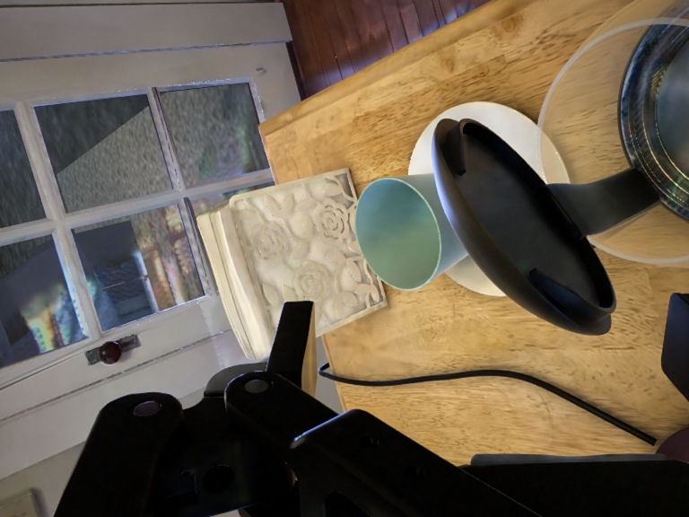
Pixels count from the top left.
- Which gripper-frame move puts the fingers right at the black power cord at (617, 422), in mm?
= right 185 / down 236 / forward 297
- Point (498, 239) — depth, in mm? Digits only.
= 231
- the move, not forward, that aims the claw at point (592, 377), in mm?
= right 170 / down 211
- Can you see if point (519, 73) is left of the fingertips?
= no
- After a 140 millimetres push forward along its pointing axis, is the end effector still shy of point (592, 377)?
= yes
